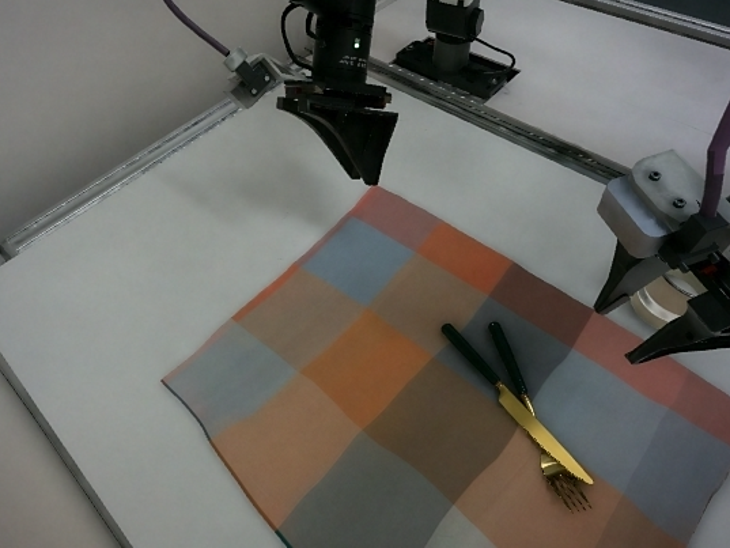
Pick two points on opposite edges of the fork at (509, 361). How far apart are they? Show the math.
True size ≈ 10.5 cm
Edges: (492, 322), (534, 417)
Apparent size = √((534 - 492)² + (417 - 322)²) = 104 px
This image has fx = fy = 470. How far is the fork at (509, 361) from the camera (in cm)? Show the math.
Distance from the camera = focal length · true size / apparent size = 470 · 10.5 / 104 = 47.5 cm
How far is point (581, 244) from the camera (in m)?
0.611
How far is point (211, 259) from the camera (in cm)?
61.7
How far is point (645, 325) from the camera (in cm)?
53.5
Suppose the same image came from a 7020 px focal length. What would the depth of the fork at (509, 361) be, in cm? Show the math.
Distance from the camera = focal length · true size / apparent size = 7020 · 10.5 / 104 = 708.8 cm
